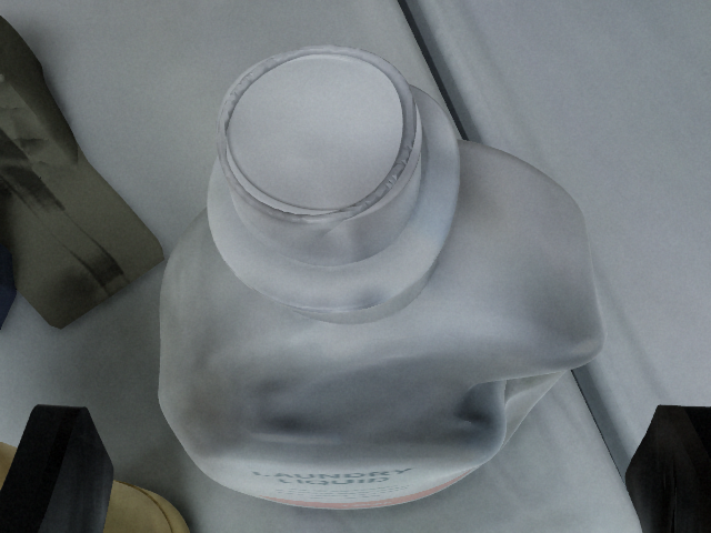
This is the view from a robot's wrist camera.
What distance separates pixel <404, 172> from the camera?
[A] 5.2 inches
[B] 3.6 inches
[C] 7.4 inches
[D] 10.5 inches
[A]
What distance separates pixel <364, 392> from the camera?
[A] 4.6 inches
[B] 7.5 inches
[B]
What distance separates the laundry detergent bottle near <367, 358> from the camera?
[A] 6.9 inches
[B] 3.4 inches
[A]
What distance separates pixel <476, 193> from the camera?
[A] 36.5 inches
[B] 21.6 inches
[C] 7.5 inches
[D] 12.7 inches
[C]
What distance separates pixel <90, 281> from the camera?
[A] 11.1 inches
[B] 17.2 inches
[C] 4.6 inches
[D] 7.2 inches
[B]
